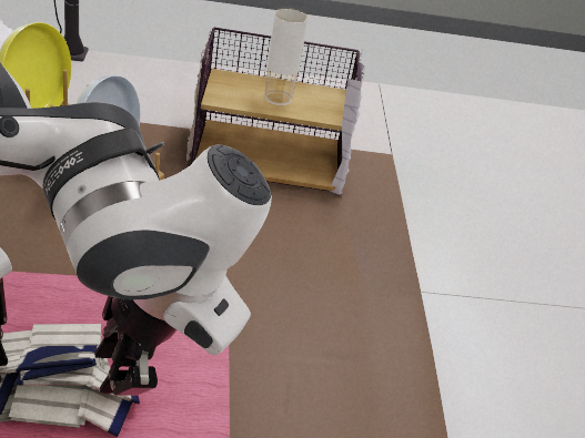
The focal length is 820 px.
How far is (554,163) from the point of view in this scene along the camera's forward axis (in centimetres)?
189.4

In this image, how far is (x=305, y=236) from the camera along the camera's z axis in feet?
5.013

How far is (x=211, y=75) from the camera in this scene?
1687mm

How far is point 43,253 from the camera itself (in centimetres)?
138.1

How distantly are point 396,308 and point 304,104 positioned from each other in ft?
1.575

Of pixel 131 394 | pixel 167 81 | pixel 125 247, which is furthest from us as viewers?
pixel 167 81

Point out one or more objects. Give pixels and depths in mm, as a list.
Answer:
- tall glass (289, 39): 1542 mm

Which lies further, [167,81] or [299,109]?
[167,81]

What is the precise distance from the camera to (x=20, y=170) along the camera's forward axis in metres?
0.707

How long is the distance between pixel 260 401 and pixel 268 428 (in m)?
0.049

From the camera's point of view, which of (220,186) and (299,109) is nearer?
(220,186)

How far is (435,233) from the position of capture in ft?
5.256

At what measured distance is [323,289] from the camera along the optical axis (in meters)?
1.414

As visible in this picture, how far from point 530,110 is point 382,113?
41.0 centimetres

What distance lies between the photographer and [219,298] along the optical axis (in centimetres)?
80.9

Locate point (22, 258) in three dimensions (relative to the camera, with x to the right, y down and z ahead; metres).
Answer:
(-0.449, 0.066, 1.362)

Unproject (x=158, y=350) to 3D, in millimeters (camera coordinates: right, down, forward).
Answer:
(-182, 179, 1113)

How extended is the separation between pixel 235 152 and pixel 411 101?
137.2cm
